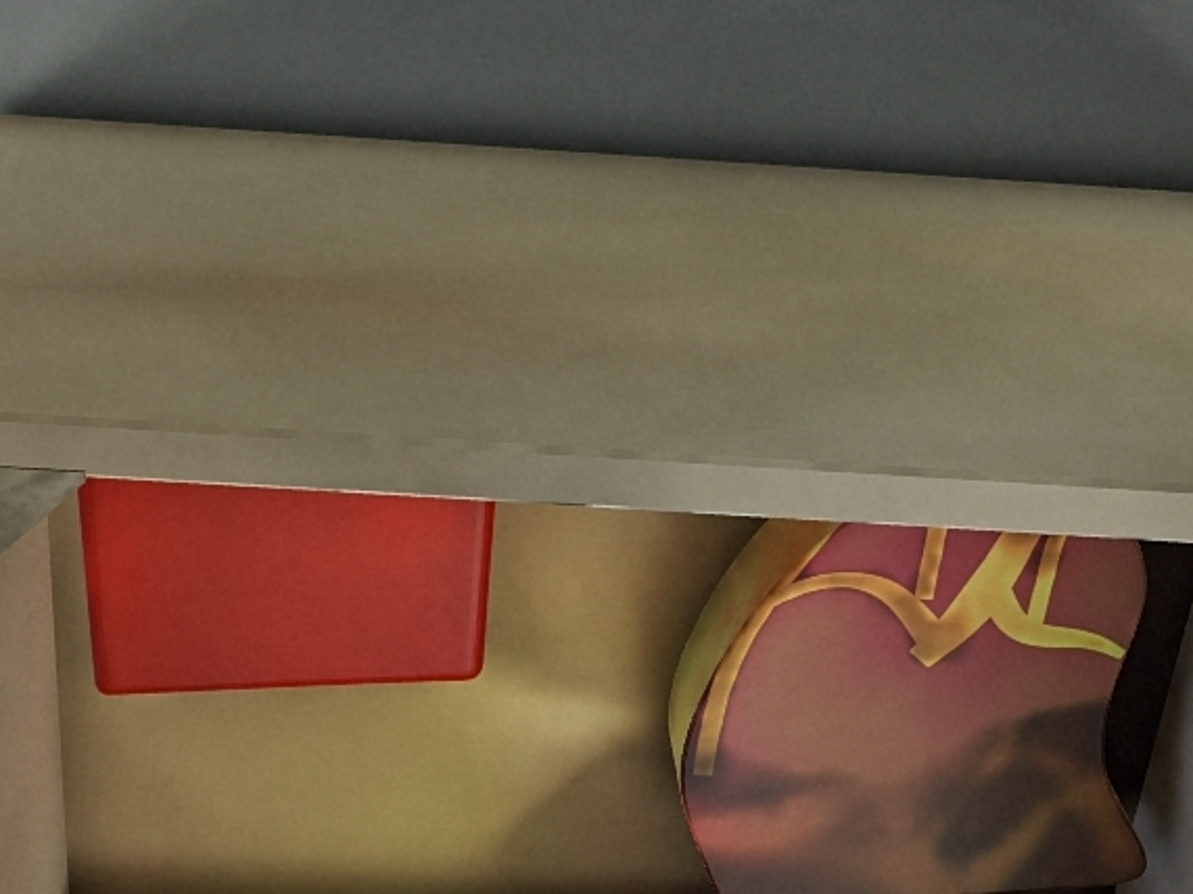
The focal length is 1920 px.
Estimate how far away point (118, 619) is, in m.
0.165
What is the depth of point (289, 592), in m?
0.164
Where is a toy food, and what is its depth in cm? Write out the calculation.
Pixel: (849, 702)
Edges: (669, 724), (1104, 724)
Apparent size = 1104 − 669 = 435 px
Physical size ≈ 4.5 cm
Distance = focal length × physical size / apparent size = 1920 × 4.5 / 435 = 19.9 cm
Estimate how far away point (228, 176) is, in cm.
17.6
